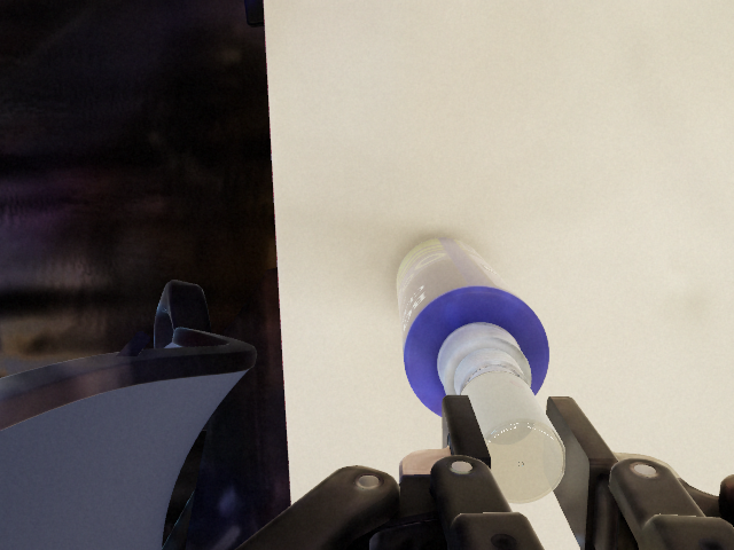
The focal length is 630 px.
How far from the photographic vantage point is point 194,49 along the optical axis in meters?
1.051

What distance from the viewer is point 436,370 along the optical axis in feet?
0.702

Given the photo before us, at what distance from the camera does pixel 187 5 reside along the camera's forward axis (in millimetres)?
1037

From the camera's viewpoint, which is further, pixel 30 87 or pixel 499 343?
pixel 30 87

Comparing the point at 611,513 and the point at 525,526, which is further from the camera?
the point at 611,513

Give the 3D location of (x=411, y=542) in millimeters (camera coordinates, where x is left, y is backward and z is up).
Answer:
(-8, -113, -49)

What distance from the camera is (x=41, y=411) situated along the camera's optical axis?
0.392 meters

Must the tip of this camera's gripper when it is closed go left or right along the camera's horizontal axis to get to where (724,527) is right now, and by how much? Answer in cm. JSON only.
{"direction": "right", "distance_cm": 1.7}

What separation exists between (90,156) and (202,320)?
55.4 cm

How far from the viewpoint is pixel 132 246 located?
111.9 centimetres

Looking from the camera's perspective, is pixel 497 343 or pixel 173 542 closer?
pixel 497 343

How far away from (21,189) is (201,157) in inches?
12.94

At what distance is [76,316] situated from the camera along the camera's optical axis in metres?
1.148

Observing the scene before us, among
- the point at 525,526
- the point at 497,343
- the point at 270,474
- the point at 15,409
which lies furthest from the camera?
the point at 270,474

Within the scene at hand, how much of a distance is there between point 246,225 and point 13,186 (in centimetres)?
41.7

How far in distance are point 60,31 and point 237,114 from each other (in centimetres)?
32.5

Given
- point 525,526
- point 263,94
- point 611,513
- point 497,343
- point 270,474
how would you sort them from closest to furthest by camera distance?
1. point 525,526
2. point 611,513
3. point 497,343
4. point 270,474
5. point 263,94

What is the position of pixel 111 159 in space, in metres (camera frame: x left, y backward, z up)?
(0.445, -1.090, 0.201)

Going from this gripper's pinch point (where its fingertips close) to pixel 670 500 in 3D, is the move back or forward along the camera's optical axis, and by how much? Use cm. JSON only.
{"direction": "back", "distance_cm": 5.8}

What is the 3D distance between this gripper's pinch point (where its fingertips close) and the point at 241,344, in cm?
47.9

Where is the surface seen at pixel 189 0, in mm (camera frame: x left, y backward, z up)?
(294, -1036, 455)

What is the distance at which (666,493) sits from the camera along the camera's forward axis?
0.111 meters

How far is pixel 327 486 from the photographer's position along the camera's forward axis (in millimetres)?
113

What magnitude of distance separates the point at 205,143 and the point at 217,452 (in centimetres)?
53.7

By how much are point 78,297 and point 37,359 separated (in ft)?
0.488

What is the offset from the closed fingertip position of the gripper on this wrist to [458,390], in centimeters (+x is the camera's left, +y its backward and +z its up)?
(0.9, -2.0, 0.7)

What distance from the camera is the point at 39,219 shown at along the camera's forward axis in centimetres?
111.5
